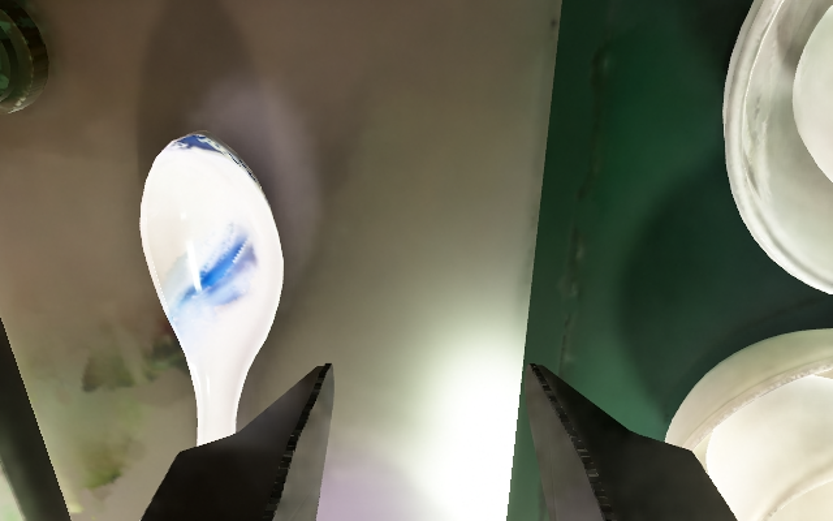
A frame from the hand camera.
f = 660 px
Measured at the fingertips, my distance to the white spoon at (232, 252) is 83 mm.
To point right at the spot at pixel (234, 162), I need to shift 42 mm to the left and 27 mm up.
Laterally, the spot at pixel (823, 315) lies away from the gripper tips by 142 mm to the right.
Compared with the fingertips, the spot at pixel (605, 259) sits off to the side by 62 mm to the right.
The approach-axis offset between the TCP and the spot at pixel (605, 259) is 114 mm.
The remaining forward travel before the fingers are even with the spot at pixel (823, 315) is 116 mm.
The spot at pixel (234, 162) lies at roughly 142 mm from the camera.
